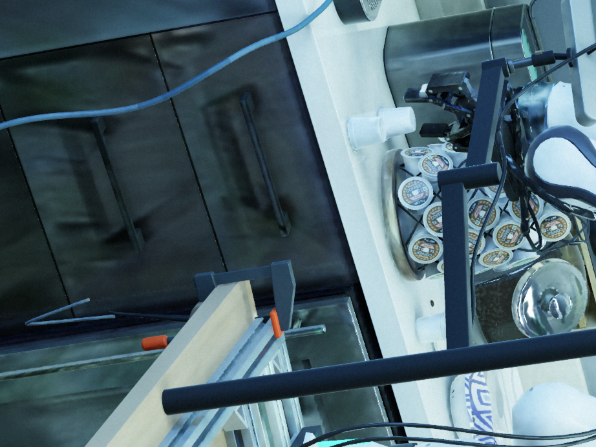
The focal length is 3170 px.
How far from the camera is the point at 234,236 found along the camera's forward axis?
15.020 feet

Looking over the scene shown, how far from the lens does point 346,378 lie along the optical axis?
3.76 meters

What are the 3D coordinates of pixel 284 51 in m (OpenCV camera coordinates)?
(-0.019, -0.240, 4.409)

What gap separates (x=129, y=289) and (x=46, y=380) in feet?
0.63

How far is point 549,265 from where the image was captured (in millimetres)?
4876

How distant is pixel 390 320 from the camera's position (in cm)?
459.9

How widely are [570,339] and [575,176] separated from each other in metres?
0.58

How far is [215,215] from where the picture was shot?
14.977 feet

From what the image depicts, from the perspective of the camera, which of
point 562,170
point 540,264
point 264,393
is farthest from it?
point 540,264

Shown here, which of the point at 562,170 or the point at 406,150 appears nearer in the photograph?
the point at 562,170

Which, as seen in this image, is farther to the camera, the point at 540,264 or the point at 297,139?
the point at 540,264

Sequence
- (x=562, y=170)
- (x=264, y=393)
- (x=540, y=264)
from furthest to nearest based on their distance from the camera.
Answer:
(x=540, y=264), (x=562, y=170), (x=264, y=393)

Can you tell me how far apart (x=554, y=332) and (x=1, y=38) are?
3.356ft

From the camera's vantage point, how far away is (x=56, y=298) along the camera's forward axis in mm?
4684

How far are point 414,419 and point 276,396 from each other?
919 mm

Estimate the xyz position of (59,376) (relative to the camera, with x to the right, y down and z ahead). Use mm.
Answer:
(-353, 227, 4694)

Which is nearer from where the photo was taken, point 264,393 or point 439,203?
point 264,393

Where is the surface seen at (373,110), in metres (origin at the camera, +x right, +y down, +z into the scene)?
(0.111, -0.165, 4.638)

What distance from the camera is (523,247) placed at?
4.61 metres

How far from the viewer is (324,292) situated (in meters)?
4.59

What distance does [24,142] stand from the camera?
14.941ft

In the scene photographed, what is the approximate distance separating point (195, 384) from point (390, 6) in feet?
3.46

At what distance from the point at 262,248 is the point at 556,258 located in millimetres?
553
